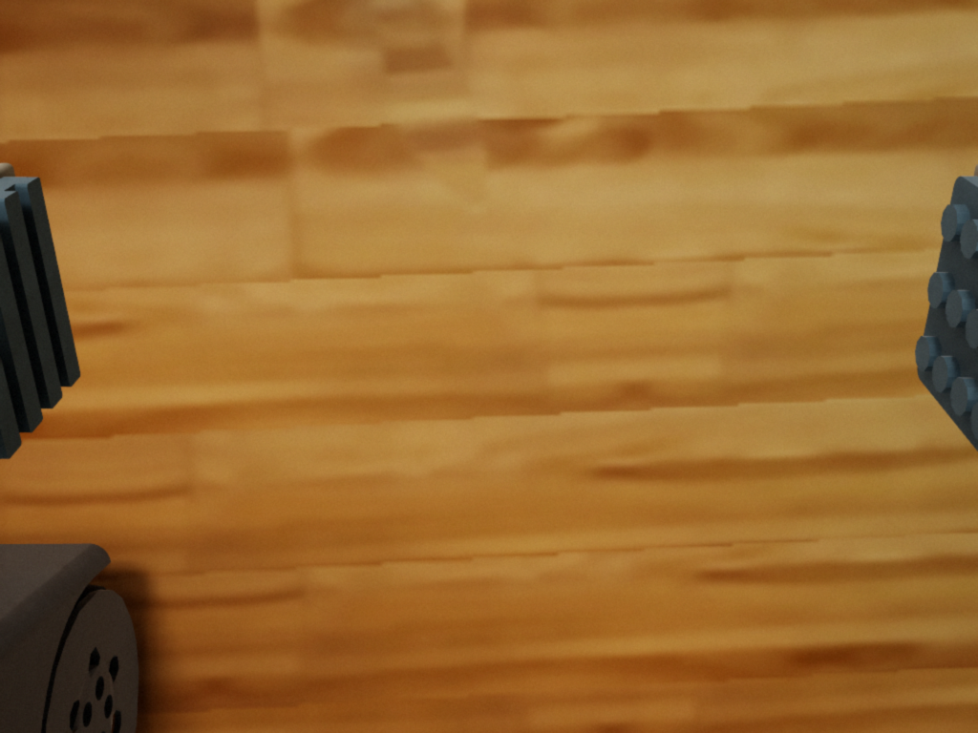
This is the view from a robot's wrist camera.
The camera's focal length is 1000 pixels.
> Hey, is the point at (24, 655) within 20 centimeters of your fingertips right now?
No
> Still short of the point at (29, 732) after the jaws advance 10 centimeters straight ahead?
Yes
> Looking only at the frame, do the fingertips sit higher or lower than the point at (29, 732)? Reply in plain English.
The fingertips are higher in the frame.
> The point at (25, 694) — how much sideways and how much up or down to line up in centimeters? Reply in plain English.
Shift it 21.1 centimeters to the left and 29.5 centimeters down.
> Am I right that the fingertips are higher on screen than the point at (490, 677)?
Yes.
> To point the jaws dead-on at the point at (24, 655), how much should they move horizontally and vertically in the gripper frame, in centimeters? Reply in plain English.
To center the point at (24, 655) on the tool axis, the gripper moves 21.1 centimeters to the left and 27.8 centimeters down.
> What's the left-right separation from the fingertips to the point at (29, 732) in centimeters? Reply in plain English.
Just about 21.1 centimeters to the left.
